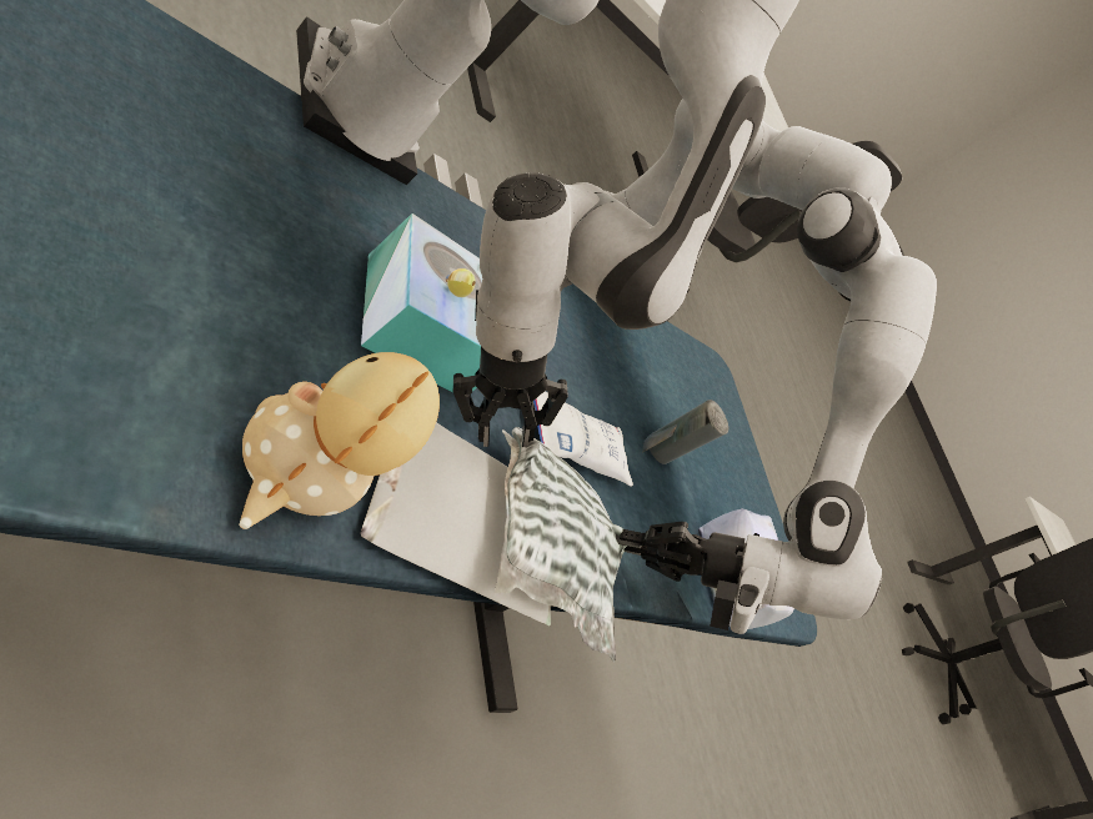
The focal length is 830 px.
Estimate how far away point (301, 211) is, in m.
1.04
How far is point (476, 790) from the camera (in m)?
1.78
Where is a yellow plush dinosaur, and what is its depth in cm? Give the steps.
Location: (390, 408)
Edge pixels: (249, 475), (439, 399)
Span in pixels = sqrt((439 - 249)^2 + (475 - 399)^2) = 205 px
Real span: about 19.4 cm
Depth = focal length * real span / span in pixels = 830 * 19.4 / 205 = 78.5 cm
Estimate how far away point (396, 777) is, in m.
1.65
